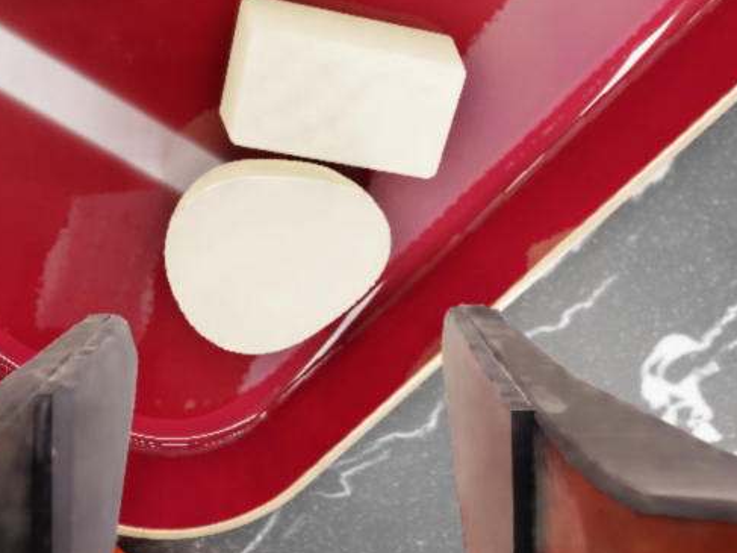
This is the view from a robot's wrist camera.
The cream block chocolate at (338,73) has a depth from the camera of 6.2 inches.
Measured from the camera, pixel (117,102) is 6.6 inches away.
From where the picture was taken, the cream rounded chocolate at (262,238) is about 6.5 inches away.
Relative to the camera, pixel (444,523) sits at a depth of 9.0 inches.
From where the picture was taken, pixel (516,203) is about 7.2 inches away.
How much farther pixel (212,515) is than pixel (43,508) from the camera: 3.2 inches.
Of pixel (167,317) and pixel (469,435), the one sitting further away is pixel (167,317).
